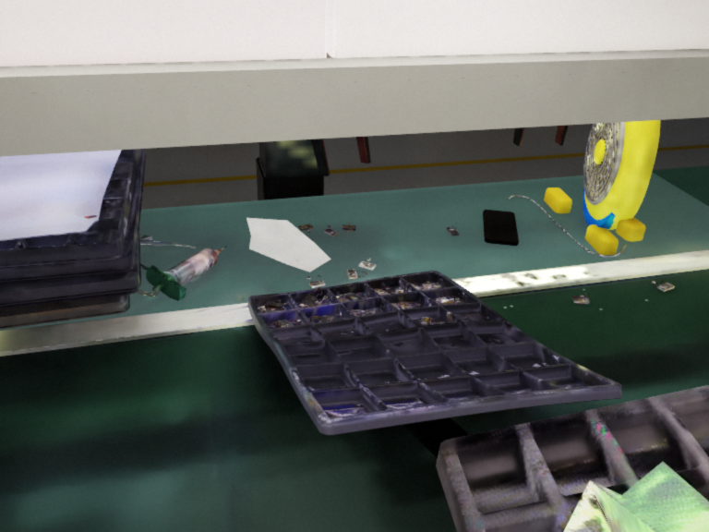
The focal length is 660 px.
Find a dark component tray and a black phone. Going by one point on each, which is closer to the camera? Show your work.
Dark component tray: pixel (344, 396), depth ~ 77.7 cm
Black phone: pixel (498, 221), depth ~ 153.1 cm
Depths: 77.7 < 153.1
Answer: dark component tray
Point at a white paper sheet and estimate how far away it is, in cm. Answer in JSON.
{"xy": [292, 248], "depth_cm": 139.6}
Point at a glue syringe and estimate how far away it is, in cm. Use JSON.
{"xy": [199, 266], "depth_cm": 127.1}
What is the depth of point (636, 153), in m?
1.326
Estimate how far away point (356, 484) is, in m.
0.865
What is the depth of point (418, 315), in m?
1.058
